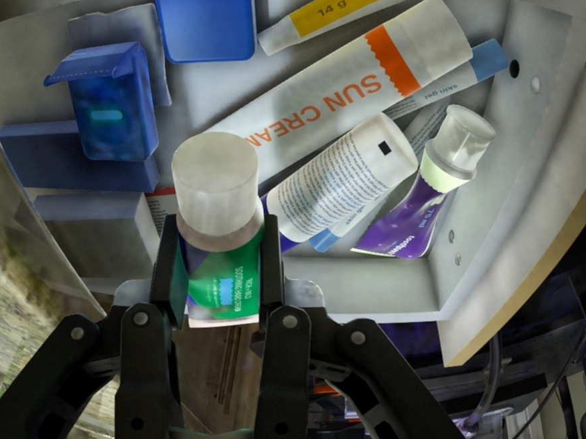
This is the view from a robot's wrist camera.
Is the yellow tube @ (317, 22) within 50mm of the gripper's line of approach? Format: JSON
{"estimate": false}

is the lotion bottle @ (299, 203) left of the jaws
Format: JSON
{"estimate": false}

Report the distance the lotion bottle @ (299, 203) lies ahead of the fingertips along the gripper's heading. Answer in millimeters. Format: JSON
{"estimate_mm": 48}

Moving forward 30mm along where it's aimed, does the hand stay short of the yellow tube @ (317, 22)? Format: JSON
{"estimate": true}

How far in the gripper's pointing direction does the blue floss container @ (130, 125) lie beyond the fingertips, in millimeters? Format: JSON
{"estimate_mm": 62}

